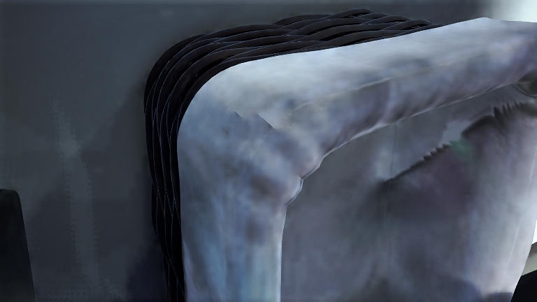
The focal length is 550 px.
To center on the spot at pixel <399, 216>, the arm must translate right.
Looking down the gripper's axis, the fingertips are behind the spot at pixel <379, 153> by 6.2 inches.
The spot at pixel <291, 263> sits 6.6 inches from the gripper's fingertips.
The remaining forward travel before the fingers are even with the spot at pixel <399, 216> is 6.5 inches.
With respect to the fingers, the spot at pixel <379, 153> is located on the right.
